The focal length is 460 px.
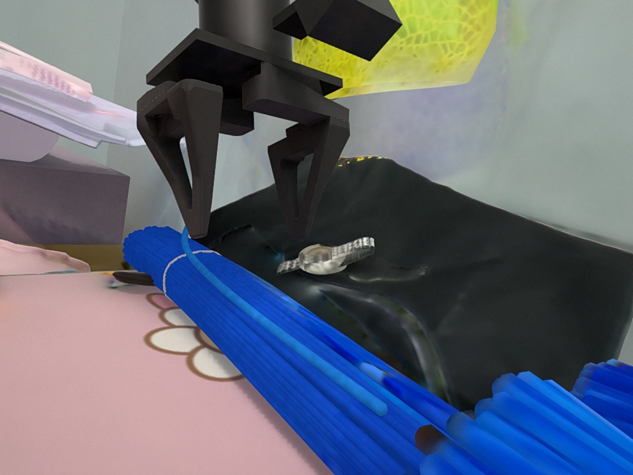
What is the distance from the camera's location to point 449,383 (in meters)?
0.246

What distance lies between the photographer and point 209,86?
0.227 m

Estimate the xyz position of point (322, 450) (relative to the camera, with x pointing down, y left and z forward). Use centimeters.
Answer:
(9.0, -0.3, 19.5)

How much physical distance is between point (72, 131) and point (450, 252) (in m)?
0.492

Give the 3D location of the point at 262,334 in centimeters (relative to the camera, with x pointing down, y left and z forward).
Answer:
(5.1, 2.9, 24.3)

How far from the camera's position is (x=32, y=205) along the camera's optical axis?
661mm

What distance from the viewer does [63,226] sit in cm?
69.8

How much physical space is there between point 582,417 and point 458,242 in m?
0.241

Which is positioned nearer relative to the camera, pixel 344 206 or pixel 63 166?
pixel 344 206

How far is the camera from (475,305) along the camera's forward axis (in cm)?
28.0

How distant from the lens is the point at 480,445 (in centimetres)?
8.7

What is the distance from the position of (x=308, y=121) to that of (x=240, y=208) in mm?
172

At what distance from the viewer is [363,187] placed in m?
0.406

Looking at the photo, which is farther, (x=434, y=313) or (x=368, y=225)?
(x=368, y=225)

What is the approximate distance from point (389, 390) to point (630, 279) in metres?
0.180

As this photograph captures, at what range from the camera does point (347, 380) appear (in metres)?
0.201

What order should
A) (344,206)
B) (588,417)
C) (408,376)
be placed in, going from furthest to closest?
(344,206), (408,376), (588,417)
